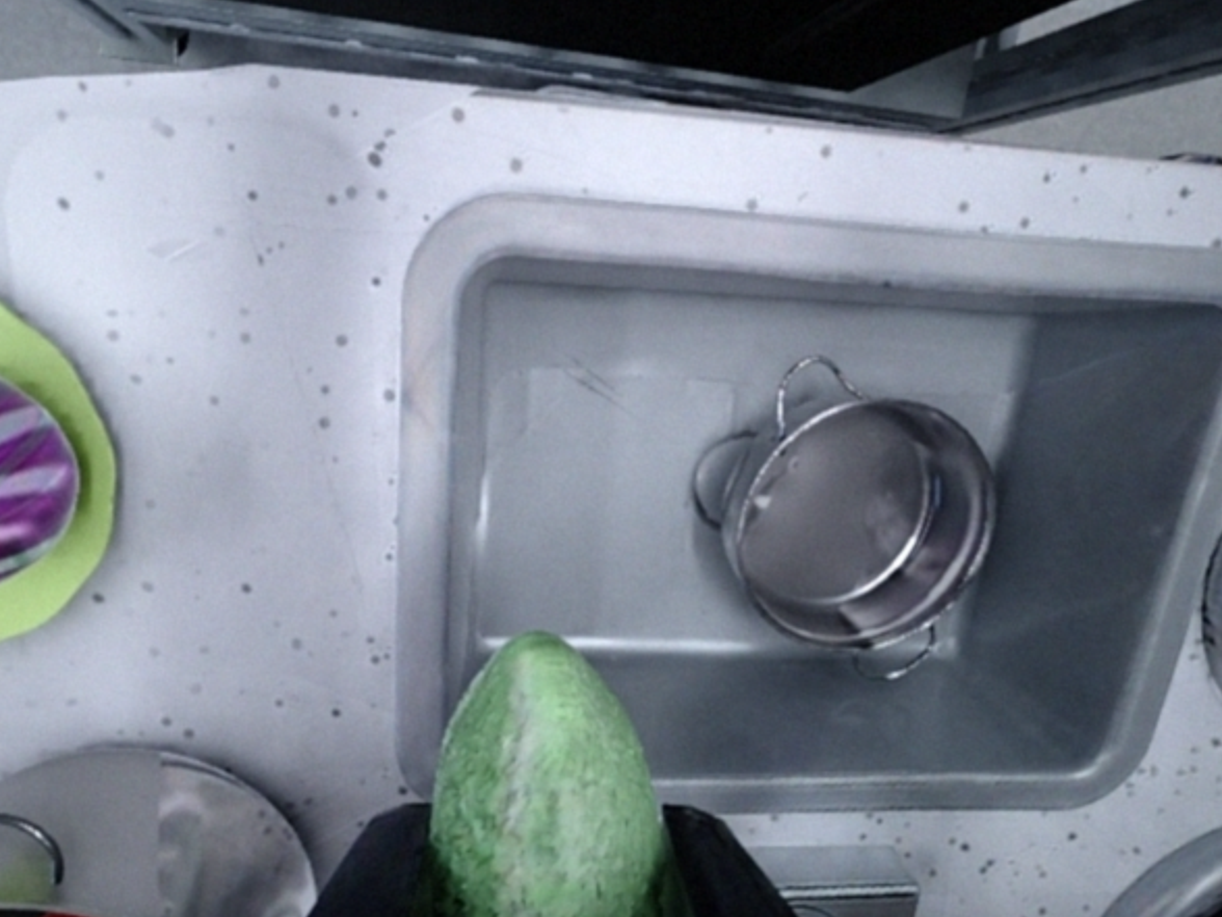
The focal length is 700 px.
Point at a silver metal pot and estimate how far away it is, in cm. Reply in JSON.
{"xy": [878, 545], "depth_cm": 28.1}
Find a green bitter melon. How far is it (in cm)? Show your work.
Location: (524, 749)
Endpoints: (434, 792), (654, 792)
Apparent size = 654 - 434 = 220 px
Real size ~ 3.8 cm
Distance = focal length * real size / apparent size = 700 * 3.8 / 220 = 12.1 cm
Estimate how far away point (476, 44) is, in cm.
45.7
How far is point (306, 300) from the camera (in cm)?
17.5
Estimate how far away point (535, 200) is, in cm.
17.2
